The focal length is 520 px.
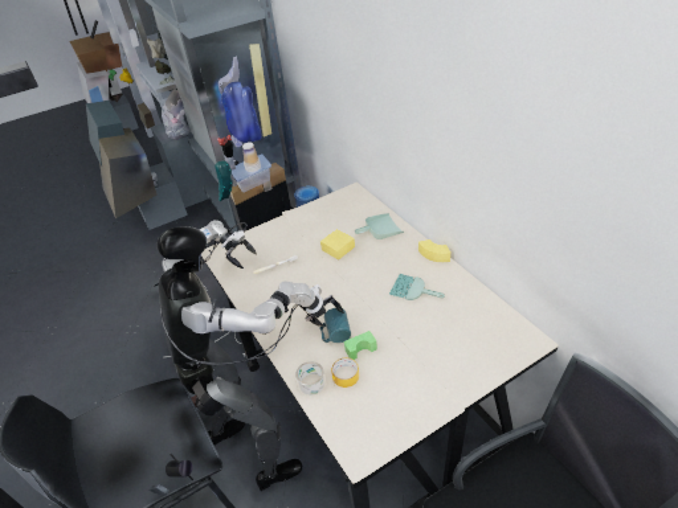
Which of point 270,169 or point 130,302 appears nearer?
point 270,169

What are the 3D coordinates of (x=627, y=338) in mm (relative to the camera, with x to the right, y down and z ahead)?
(796, 232, 1449)

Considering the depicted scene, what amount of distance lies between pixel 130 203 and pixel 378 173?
1726 millimetres

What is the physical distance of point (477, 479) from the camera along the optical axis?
1.704 meters

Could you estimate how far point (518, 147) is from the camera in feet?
4.930

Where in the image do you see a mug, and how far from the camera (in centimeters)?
[338,335], 176.4 centimeters

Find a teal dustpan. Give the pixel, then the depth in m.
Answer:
[379,222], 2.263 m

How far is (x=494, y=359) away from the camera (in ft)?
5.558

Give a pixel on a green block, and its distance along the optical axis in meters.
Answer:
(367, 343), 1.741 meters

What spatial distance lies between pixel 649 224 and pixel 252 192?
2.061 m

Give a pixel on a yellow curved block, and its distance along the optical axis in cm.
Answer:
(440, 255), 202.8 cm

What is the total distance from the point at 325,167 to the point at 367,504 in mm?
1679

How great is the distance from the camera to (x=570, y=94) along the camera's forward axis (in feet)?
4.198

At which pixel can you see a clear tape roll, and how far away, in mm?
[314, 390], 1634 mm

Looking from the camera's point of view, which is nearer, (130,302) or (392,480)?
(392,480)

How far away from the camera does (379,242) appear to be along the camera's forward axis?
2169mm

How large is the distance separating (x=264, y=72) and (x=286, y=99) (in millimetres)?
188

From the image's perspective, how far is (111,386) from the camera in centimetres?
270.8

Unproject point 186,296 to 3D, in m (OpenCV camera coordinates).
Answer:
(-0.461, 0.130, 1.579)

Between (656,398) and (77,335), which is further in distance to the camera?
(77,335)

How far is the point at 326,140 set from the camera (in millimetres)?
2621

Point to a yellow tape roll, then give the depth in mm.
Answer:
(347,361), 1707 mm

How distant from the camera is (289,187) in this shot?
3423 mm
